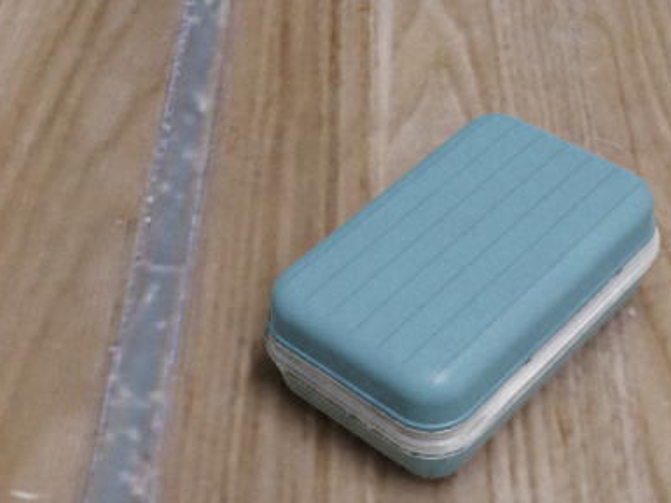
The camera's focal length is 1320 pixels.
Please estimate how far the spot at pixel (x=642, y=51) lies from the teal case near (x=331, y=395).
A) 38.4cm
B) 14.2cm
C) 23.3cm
C
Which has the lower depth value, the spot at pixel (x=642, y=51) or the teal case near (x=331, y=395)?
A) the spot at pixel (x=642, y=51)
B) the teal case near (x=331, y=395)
B
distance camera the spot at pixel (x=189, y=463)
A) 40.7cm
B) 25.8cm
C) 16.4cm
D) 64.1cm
A
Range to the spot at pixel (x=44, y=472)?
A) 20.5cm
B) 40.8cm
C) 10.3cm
B
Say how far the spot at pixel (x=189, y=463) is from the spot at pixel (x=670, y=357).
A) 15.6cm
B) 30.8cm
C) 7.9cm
A
